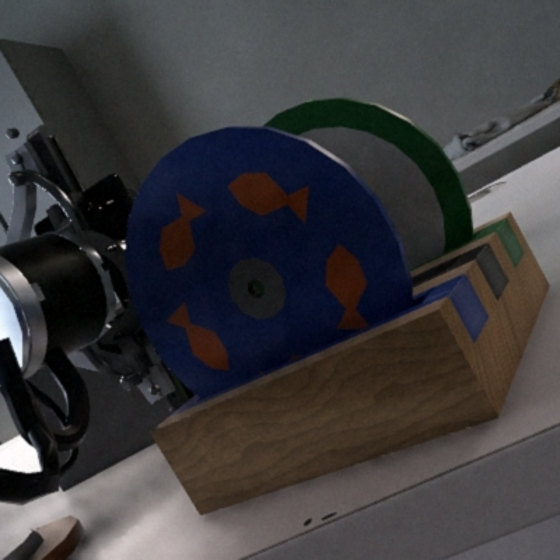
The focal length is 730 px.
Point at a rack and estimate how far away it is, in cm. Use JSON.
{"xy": [419, 395], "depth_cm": 23.8}
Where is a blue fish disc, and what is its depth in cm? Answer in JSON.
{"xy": [181, 240], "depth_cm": 28.1}
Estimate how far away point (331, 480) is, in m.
0.257
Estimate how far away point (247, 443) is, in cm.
27.4
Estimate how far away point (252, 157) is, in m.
0.258
